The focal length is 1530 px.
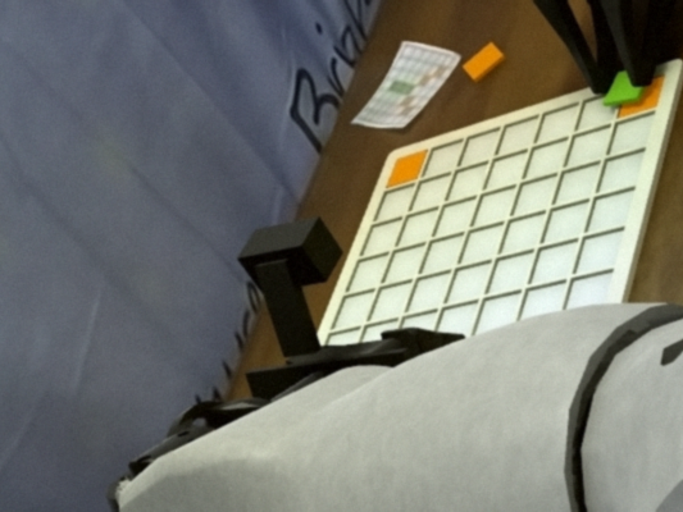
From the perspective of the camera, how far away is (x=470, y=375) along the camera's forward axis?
17.19 inches

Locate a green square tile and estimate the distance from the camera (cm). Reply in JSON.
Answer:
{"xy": [618, 94], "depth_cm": 89.9}

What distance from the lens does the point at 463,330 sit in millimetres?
860

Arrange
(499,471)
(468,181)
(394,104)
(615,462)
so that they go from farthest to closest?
(394,104) → (468,181) → (499,471) → (615,462)

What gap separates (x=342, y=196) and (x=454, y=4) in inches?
7.34

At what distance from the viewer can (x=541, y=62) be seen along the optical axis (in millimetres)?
1001

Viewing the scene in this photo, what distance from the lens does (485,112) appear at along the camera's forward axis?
3.298ft

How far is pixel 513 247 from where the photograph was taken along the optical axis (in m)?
0.882

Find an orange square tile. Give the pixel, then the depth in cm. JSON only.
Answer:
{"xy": [491, 55], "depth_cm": 104.1}

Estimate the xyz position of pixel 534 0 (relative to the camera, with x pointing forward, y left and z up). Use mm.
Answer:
(900, -114, 150)

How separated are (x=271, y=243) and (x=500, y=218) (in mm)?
204

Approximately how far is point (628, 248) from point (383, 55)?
1.284 ft

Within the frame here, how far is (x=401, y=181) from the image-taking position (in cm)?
100.3

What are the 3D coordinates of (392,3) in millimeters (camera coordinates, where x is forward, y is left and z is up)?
(1202, -40, 199)

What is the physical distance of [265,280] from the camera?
2.464ft

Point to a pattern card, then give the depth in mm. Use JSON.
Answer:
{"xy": [423, 63], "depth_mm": 1098}

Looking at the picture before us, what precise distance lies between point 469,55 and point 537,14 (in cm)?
5.6

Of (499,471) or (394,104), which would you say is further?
(394,104)

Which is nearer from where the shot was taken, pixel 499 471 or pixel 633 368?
pixel 633 368

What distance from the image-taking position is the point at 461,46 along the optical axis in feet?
3.555
